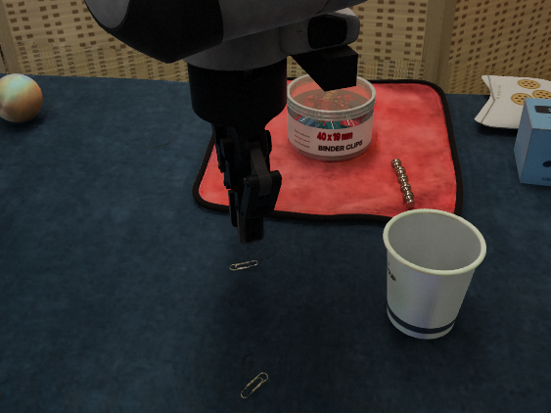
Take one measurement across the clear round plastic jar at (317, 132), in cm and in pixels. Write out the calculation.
Real span ≈ 10.0 cm
Endpoints: (287, 132), (371, 134)
Span in pixels = √((371 − 287)² + (134 − 132)²) = 84 px
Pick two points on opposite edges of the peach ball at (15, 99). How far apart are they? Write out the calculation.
Real span ≈ 6.3 cm
Endpoints: (0, 115), (34, 81)
Span in pixels = √((34 − 0)² + (115 − 81)²) = 48 px
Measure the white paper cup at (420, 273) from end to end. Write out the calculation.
Real span ≈ 10.4 cm
Endpoints: (396, 326), (448, 212)
Span in pixels = √((448 − 396)² + (326 − 212)²) = 125 px
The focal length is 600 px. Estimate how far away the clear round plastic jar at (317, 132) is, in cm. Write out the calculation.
Depth = focal length × real span / span in pixels = 600 × 10.0 / 84 = 71.4 cm
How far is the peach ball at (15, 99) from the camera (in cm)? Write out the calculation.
Depth = focal length × real span / span in pixels = 600 × 6.3 / 48 = 78.8 cm
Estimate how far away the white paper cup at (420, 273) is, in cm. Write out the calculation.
Depth = focal length × real span / span in pixels = 600 × 10.4 / 125 = 49.9 cm
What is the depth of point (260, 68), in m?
0.423
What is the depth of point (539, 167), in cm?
65.3
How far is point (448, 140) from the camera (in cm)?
74.1
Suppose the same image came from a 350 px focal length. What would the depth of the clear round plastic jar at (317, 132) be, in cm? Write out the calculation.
Depth = focal length × real span / span in pixels = 350 × 10.0 / 84 = 41.7 cm
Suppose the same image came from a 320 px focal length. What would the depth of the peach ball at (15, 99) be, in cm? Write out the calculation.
Depth = focal length × real span / span in pixels = 320 × 6.3 / 48 = 42.0 cm
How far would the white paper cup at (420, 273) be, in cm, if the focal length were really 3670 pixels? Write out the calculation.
Depth = focal length × real span / span in pixels = 3670 × 10.4 / 125 = 305.3 cm
